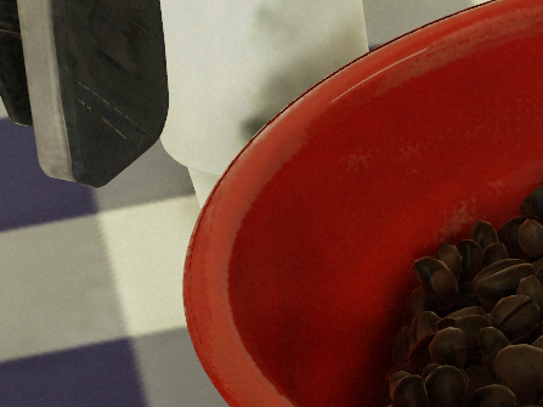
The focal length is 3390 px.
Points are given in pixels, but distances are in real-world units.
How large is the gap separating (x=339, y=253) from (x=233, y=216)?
33mm

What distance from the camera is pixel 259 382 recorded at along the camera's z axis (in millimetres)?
480

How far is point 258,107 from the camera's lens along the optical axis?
59.7cm

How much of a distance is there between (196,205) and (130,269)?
0.074 ft

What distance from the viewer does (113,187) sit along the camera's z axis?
643 millimetres

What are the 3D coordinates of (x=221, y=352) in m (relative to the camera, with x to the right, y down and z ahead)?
(-0.007, 0.022, 0.488)

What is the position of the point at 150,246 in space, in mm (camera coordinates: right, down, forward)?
(-22, 8, 624)

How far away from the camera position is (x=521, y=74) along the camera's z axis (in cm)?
56.6

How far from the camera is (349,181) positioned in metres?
0.55

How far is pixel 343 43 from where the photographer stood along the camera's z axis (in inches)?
23.59

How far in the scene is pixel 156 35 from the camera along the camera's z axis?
1.342 ft

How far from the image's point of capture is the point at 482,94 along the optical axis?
565 millimetres

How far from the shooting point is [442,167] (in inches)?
22.19

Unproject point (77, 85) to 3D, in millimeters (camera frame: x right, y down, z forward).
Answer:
(-23, -14, 394)
